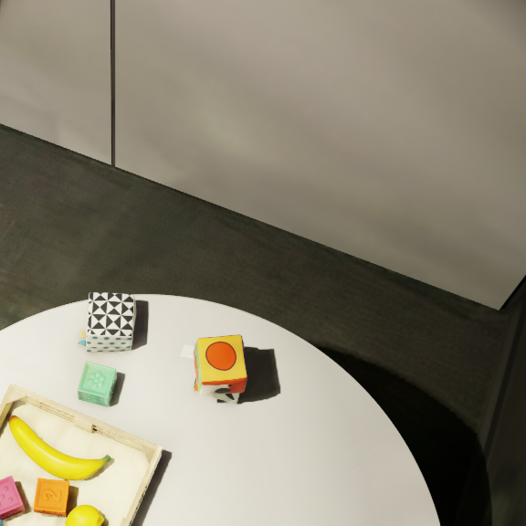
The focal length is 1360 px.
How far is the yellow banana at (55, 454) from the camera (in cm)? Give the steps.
True size ≈ 15.5 cm
Edges: (12, 436), (96, 472)
Apparent size = √((96 − 12)² + (472 − 436)²) = 91 px
Distance from the camera = focal length × true size ÷ apparent size = 1360 × 15.5 ÷ 91 = 231.6 cm
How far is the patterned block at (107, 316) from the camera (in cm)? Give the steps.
True size ≈ 10.5 cm
Edges: (104, 351), (110, 293)
Apparent size = √((110 − 104)² + (351 − 293)²) = 58 px
Distance from the camera = focal length × true size ÷ apparent size = 1360 × 10.5 ÷ 58 = 246.2 cm
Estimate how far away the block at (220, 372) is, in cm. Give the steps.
True size ≈ 9.9 cm
Edges: (217, 336), (222, 393)
Apparent size = √((222 − 217)² + (393 − 336)²) = 57 px
Distance from the camera = focal length × true size ÷ apparent size = 1360 × 9.9 ÷ 57 = 236.2 cm
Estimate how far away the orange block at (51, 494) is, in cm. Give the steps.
True size ≈ 5.8 cm
Edges: (49, 514), (53, 479)
Apparent size = √((53 − 49)² + (514 − 479)²) = 35 px
Distance from the camera = focal length × true size ÷ apparent size = 1360 × 5.8 ÷ 35 = 225.4 cm
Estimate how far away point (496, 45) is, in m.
2.319
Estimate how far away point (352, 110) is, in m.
2.684
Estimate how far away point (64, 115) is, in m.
3.185
